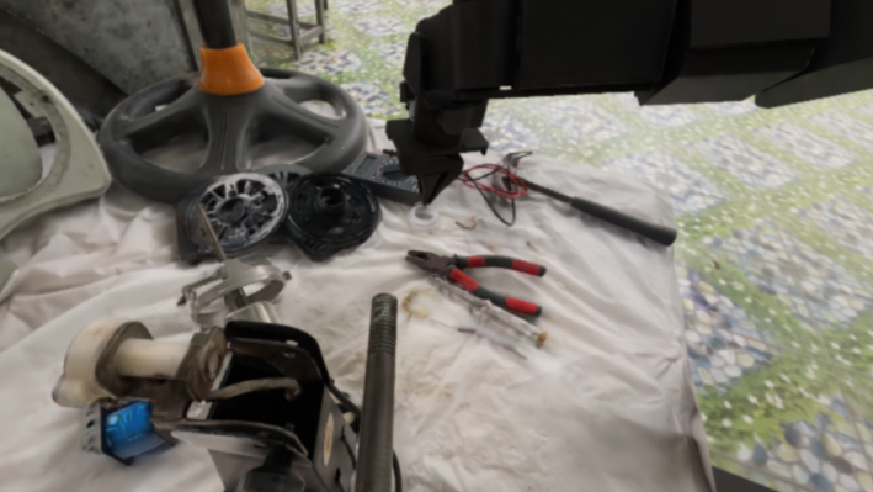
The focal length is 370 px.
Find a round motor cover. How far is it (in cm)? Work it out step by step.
Pixel: (240, 233)
Edge pixels: (176, 221), (290, 210)
Span in the image = sqrt((290 - 176)^2 + (221 - 210)^2) = 115 px
Physical span ≈ 14.1 cm
Distance = focal length * physical span / span in the image = 370 * 14.1 / 115 = 45.4 cm
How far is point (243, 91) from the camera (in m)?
0.550
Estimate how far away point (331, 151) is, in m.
0.554
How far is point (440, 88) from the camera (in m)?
0.315
